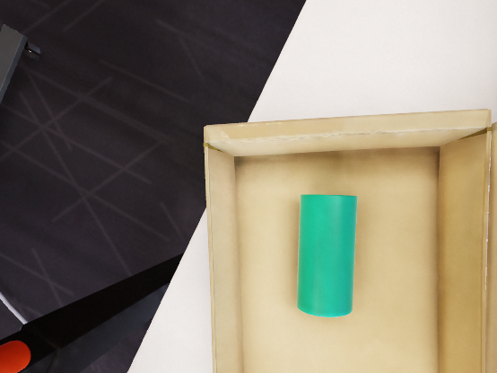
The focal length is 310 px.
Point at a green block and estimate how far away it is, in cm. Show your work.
Position in the image: (336, 216)
Opposite edges: (324, 317), (328, 195)
Apparent size = sqrt((328 - 324)^2 + (317 - 195)^2) = 122 px
Physical size ≈ 5.9 cm
Distance from the camera = focal length * physical size / apparent size = 310 * 5.9 / 122 = 15.0 cm
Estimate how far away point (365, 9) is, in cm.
17.2
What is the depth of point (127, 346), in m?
1.007
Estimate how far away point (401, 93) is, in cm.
17.3
